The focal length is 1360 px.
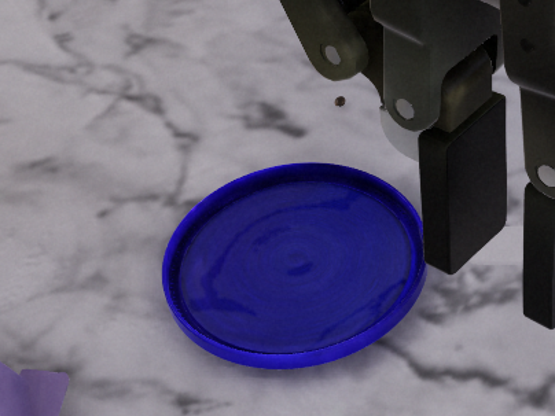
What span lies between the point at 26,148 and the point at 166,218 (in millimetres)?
72

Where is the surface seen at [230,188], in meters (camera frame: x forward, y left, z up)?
(0.477, 0.016, 0.007)

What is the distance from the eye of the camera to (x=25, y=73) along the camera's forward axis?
1.807ft

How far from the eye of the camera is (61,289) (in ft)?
1.515

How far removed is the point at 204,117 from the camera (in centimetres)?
51.6

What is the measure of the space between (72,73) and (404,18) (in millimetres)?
322

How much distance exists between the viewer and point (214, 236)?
464mm

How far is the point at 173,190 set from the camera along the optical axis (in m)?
0.489

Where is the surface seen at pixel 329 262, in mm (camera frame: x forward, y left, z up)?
(447, -17, -18)

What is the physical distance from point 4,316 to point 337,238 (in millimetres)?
112

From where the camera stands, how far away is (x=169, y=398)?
42.2 cm

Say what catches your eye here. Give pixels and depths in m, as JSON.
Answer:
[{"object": "blue lid", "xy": [291, 250], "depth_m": 0.453}]

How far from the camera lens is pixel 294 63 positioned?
53.2cm

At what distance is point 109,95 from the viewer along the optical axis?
0.533 metres
